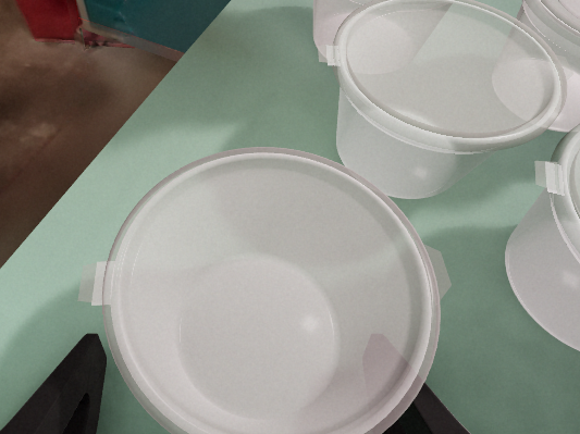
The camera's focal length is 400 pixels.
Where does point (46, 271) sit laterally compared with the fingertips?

Close to 6.5 centimeters left.

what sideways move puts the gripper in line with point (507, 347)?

Approximately 8.6 centimeters right.

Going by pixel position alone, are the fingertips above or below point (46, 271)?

In the photo, the fingertips are below point (46, 271).

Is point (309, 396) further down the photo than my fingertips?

Yes.

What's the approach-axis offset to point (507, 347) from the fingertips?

About 0.6 centimeters, forward only.

